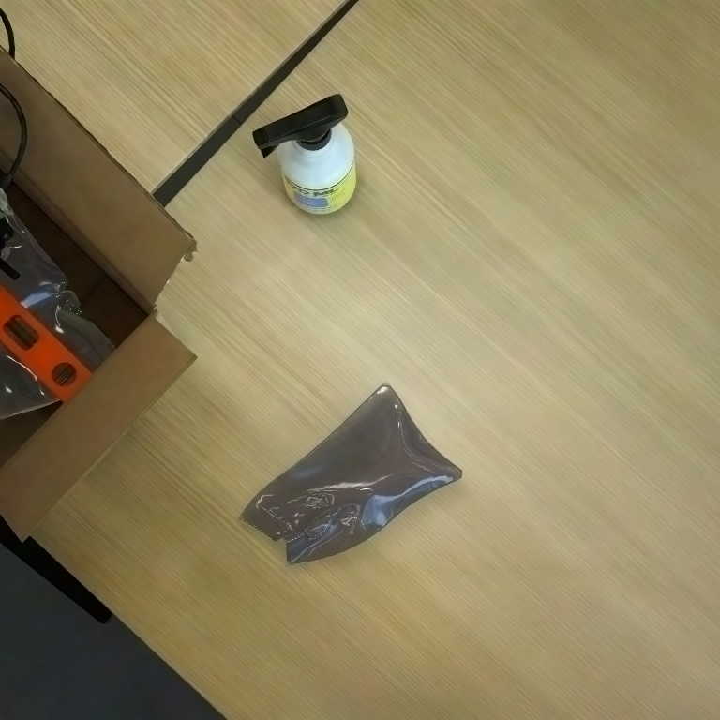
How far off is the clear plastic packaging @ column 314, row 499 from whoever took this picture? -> 1.89 m.
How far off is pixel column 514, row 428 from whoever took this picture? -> 1.95 m.
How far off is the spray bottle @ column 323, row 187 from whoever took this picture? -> 1.86 m.
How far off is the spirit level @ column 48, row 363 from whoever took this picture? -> 1.86 m.
